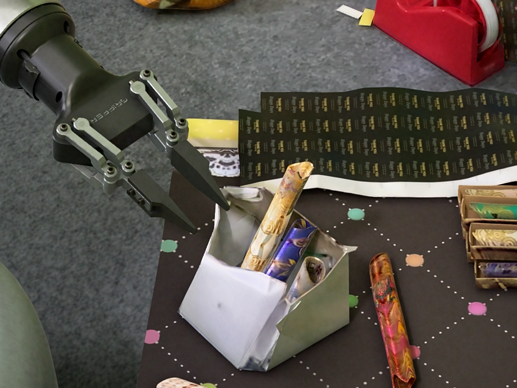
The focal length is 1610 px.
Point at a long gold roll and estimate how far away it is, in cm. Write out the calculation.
Location: (269, 233)
Edges: (267, 210), (288, 220)
Span in pixels = √((288 - 267)² + (220 - 210)²) = 23 px
Physical span ≈ 1.8 cm
Depth = focal length × physical span / span in pixels = 1610 × 1.8 / 23 = 126.0 cm
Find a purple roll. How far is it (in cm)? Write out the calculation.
Location: (288, 261)
Edges: (280, 244), (301, 256)
Span in pixels = √((301 - 280)² + (256 - 244)²) = 24 px
Physical span ≈ 1.8 cm
Depth = focal length × physical span / span in pixels = 1610 × 1.8 / 24 = 120.8 cm
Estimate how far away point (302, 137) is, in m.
1.365
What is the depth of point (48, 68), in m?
1.155
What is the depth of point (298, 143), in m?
1.357
